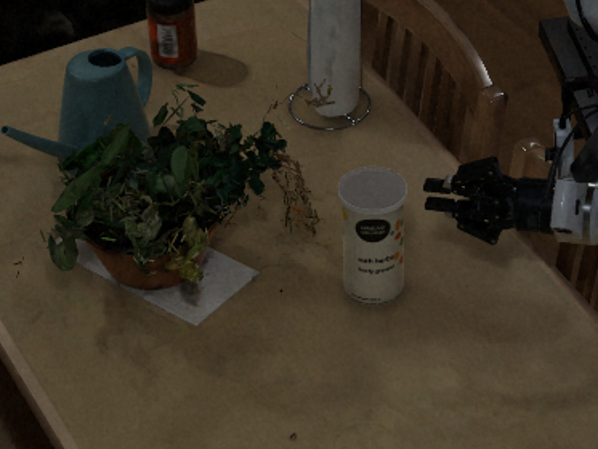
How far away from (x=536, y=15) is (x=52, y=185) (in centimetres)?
181.9

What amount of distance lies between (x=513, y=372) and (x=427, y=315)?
0.531 feet

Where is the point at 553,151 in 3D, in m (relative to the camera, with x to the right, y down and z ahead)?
(0.340, -0.097, 3.169)

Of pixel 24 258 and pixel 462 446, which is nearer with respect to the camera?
pixel 462 446

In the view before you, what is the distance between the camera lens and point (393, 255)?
3243 millimetres

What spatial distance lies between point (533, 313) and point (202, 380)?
46.6cm

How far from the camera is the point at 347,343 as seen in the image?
3.23 metres

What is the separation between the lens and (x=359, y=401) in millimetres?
3149

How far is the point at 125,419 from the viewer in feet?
10.30

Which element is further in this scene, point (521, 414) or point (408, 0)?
point (408, 0)

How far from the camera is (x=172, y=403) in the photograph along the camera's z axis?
3.16m

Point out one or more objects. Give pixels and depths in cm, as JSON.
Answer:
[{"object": "red jar", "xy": [172, 39], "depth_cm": 368.4}, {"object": "green plant", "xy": [106, 183], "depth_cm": 330.5}, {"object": "white can", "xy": [363, 239], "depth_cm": 321.4}]

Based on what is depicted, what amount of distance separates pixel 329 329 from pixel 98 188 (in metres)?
0.37

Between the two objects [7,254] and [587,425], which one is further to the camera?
[7,254]

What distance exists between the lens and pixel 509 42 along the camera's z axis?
16.389 ft

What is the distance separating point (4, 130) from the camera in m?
3.32

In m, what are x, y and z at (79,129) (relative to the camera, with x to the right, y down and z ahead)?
(-0.322, -0.140, 3.473)

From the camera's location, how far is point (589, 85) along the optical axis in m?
3.55
